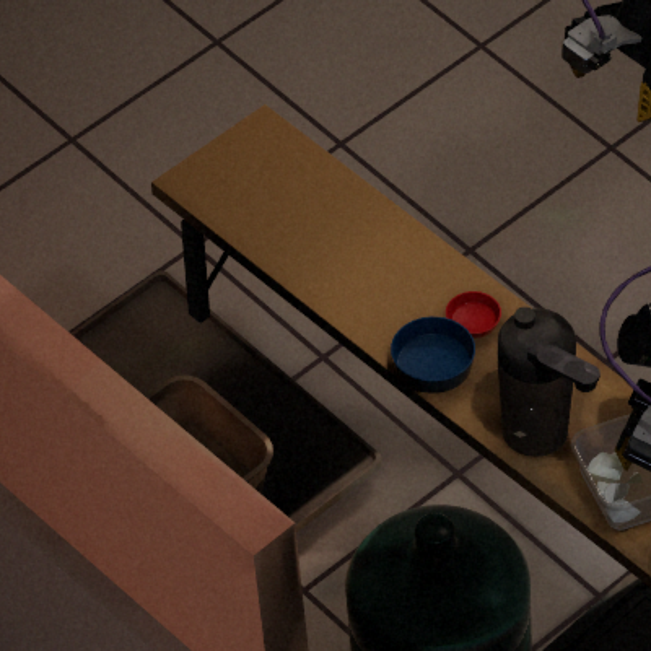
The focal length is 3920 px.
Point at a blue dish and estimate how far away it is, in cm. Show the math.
Pixel: (446, 365)
Edge pixels: (392, 354), (474, 354)
Span in pixels = 474 − 392 = 82 px
Actual span ≈ 9.8 cm
Distance from the camera = focal length × actual span / span in pixels = 3920 × 9.8 / 82 = 468.5 cm
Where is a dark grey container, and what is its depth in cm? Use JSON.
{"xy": [541, 386], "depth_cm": 448.6}
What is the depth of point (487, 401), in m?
4.65
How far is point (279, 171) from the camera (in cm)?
489.0
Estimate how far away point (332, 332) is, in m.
4.74
